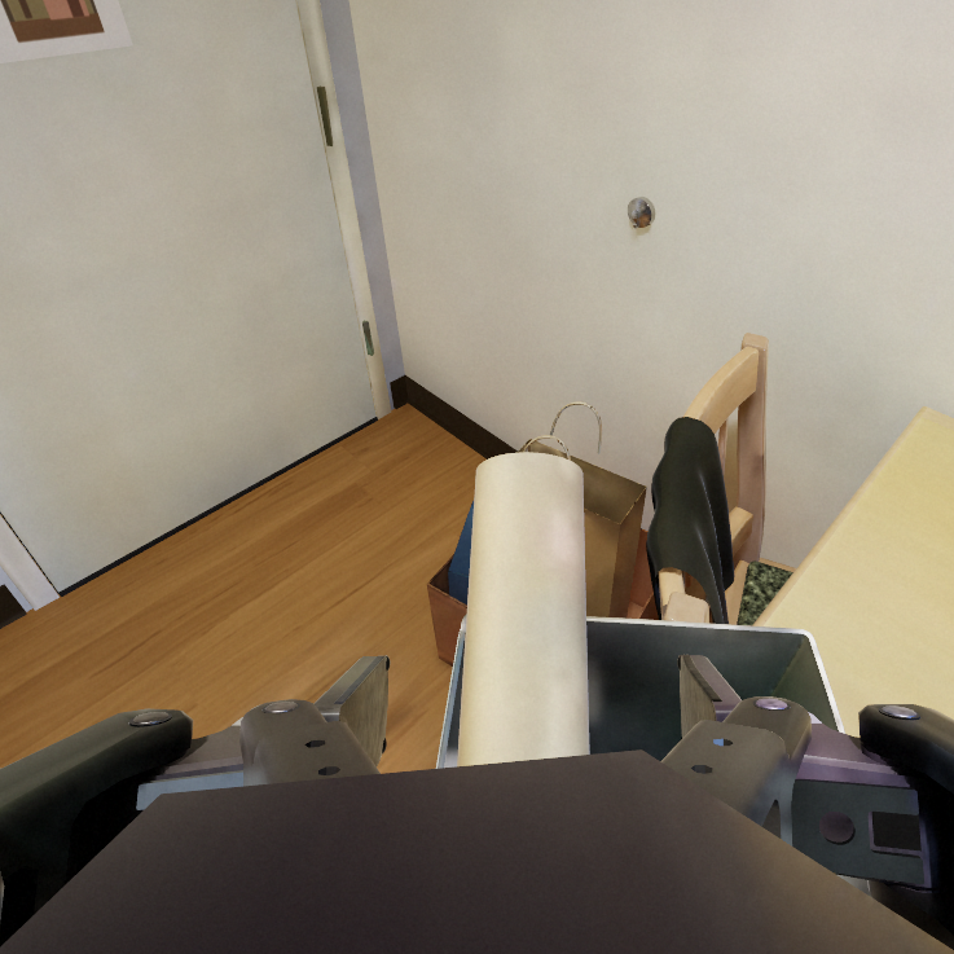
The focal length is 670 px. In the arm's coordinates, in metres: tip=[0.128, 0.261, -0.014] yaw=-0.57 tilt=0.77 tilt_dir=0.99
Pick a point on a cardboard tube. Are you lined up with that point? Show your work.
Cardboard tube: at (535, 524)
Where the gripper would land if it went straight down: (534, 826)
Error right in the image ≈ 0.000 m
Error up in the image ≈ 0.088 m
Image right, in the arm's axes = (cos(yaw), sin(yaw)) = (cos(-0.57), sin(-0.57)) = (0.842, -0.540)
Image up, in the arm's axes = (-sin(yaw), cos(yaw)) = (0.540, 0.842)
Move = error right × image right + error up × image up = 0.000 × (0.842, -0.540) + 0.088 × (0.540, 0.842) = (0.048, 0.074) m
Goal = tip + move = (0.128, 0.261) + (0.048, 0.074) = (0.176, 0.335) m
Distance to move = √(0.048² + 0.074²) = 0.088 m
Lined up (within 0.02 m)? 0.088 ≥ 0.02, so no
